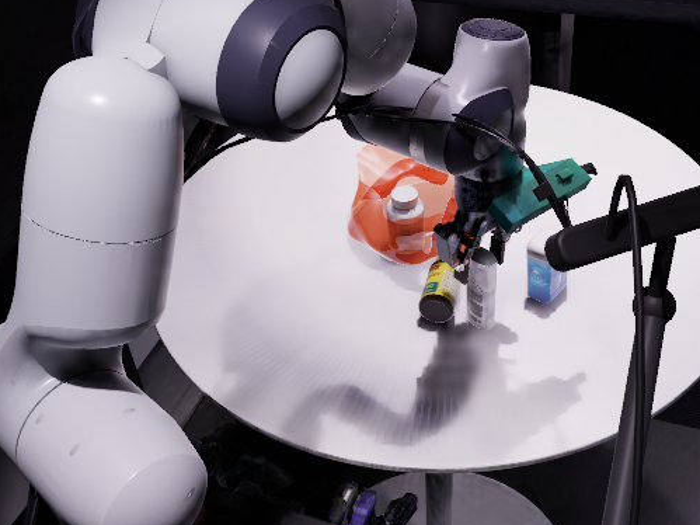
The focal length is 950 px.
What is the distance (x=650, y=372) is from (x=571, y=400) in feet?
1.594

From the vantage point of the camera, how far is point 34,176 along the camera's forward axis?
627 mm

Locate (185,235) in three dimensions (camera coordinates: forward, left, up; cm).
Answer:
(151.3, 26.3, 4.4)

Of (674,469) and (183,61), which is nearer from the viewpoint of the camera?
(183,61)

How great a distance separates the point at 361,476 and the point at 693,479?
814mm

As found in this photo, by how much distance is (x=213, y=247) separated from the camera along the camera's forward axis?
4.870 ft

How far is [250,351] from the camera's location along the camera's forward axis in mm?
1310

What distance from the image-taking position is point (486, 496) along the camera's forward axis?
7.616 ft

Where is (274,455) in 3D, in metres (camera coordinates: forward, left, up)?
(2.489, 0.200, -0.509)

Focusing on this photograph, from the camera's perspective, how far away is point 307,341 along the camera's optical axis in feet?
4.318

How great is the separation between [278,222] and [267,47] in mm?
923

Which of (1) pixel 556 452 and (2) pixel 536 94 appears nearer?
(1) pixel 556 452

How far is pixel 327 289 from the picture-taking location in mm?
1393

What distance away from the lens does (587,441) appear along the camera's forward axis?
1157mm

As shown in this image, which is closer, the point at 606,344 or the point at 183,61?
the point at 183,61

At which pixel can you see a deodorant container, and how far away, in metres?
(477,301), 1.278 metres

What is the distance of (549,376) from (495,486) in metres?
1.179

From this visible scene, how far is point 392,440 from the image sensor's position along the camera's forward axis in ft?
3.866
